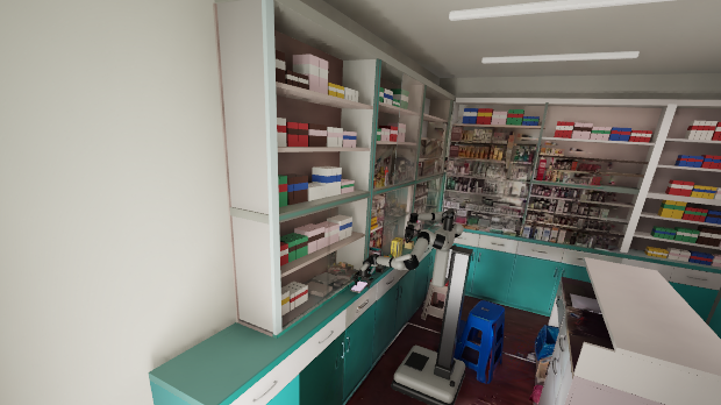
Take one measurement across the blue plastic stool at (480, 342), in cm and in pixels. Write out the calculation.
True size ≈ 60.9 cm
Opposite edges: (476, 370), (487, 301)
Size in pixels = √((487 − 476)² + (370 − 301)²) = 70 px
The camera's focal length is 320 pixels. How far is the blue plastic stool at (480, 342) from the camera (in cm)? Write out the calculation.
Depth = focal length × true size / size in pixels = 320 × 60.9 / 70 = 278.4 cm
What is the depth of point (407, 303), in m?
3.417
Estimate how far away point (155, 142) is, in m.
1.309
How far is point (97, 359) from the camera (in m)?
1.280
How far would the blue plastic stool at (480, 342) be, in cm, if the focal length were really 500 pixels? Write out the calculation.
Depth = focal length × true size / size in pixels = 500 × 60.9 / 70 = 435.0 cm
